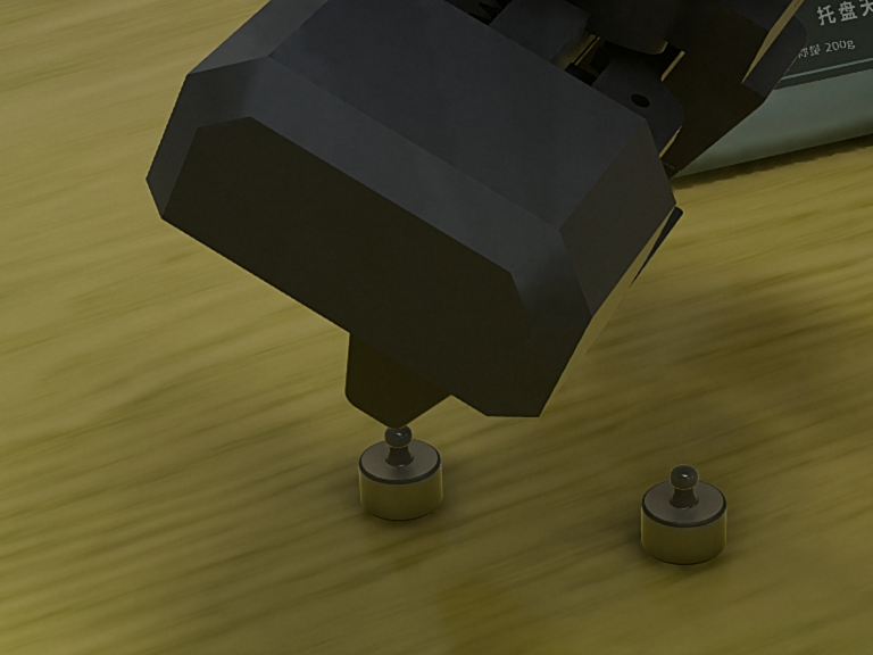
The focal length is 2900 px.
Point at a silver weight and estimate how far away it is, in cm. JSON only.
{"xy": [407, 486], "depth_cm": 50.3}
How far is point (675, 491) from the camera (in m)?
0.491
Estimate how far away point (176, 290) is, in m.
0.582
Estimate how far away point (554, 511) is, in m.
0.508
